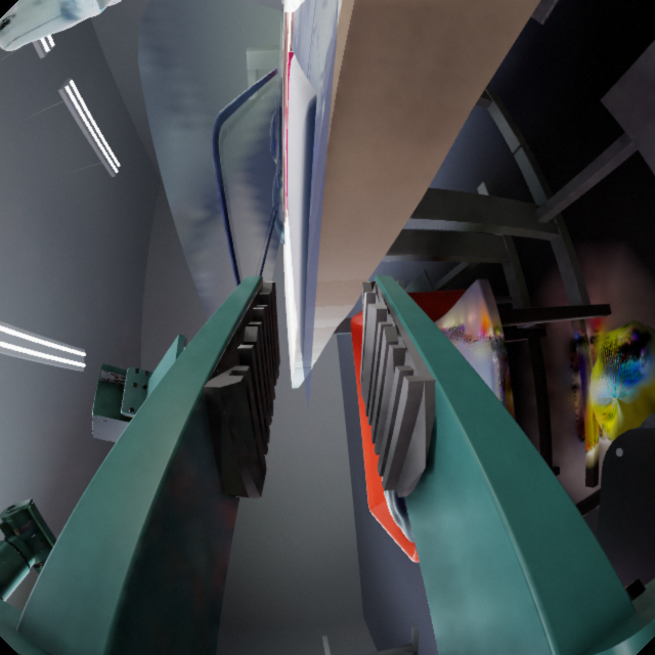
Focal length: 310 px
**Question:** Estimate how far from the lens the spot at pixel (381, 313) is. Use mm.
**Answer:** ~54 millimeters.

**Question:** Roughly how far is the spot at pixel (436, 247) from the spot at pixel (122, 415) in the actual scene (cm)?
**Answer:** ~88.0 centimeters.

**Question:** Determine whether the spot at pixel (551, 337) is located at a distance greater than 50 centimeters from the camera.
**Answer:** Yes.

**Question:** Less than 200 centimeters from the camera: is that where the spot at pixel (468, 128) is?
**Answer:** Yes.

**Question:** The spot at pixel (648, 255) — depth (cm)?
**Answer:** ~41.5 centimeters.

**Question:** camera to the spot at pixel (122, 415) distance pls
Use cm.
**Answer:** ~19.5 centimeters.

